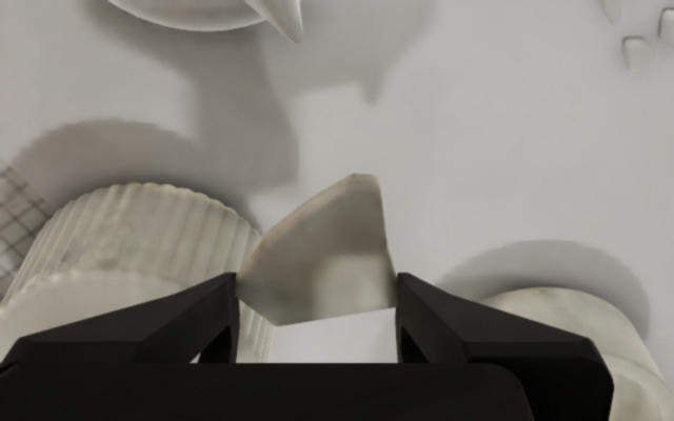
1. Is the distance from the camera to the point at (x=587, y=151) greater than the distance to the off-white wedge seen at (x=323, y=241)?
Yes.
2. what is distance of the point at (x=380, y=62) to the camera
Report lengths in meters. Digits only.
0.211
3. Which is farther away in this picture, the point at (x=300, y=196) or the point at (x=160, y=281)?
point at (x=300, y=196)
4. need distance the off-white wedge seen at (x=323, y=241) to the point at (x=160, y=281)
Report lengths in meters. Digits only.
0.053
